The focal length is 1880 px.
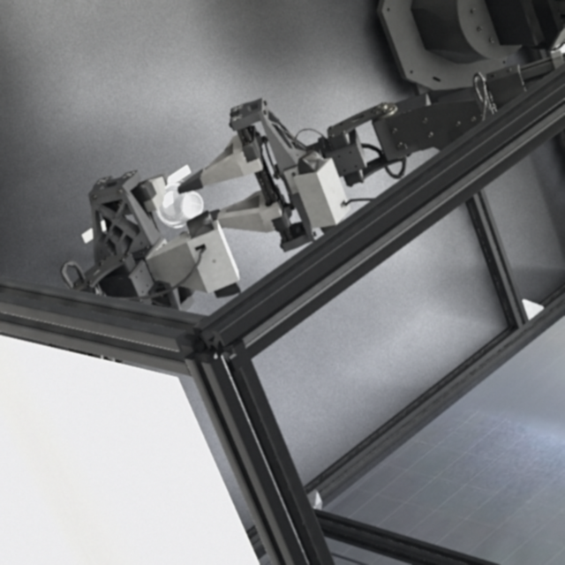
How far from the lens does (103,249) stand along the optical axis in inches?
72.28

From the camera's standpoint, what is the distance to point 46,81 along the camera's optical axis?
6.291 feet

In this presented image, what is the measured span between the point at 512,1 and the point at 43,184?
0.57 m

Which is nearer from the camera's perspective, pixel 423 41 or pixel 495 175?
pixel 495 175

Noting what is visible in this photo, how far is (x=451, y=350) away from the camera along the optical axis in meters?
2.30

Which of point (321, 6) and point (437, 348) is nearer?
point (321, 6)

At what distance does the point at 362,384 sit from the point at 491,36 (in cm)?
43.1

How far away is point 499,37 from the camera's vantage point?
213.9 cm

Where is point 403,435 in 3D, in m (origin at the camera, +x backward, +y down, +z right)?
(-2.235, 0.182, 0.144)

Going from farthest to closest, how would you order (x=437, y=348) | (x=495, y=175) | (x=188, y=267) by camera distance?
(x=437, y=348), (x=188, y=267), (x=495, y=175)

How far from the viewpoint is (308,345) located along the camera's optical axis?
2160 millimetres

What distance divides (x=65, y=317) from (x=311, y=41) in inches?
50.79

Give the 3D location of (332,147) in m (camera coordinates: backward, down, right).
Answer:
(-1.868, -0.133, 0.049)

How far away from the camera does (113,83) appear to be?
77.42 inches

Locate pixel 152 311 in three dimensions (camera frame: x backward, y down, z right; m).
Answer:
(-0.836, 0.013, -0.058)

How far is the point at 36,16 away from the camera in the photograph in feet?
6.25

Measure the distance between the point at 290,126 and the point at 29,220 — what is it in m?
0.35

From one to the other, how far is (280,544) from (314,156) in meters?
1.00

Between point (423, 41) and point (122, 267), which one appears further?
point (423, 41)

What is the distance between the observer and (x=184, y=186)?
1909 millimetres

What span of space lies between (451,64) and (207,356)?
4.754 feet

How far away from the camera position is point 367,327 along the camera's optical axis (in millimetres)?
2212

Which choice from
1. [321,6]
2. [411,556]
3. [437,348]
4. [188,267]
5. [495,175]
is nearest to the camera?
[495,175]
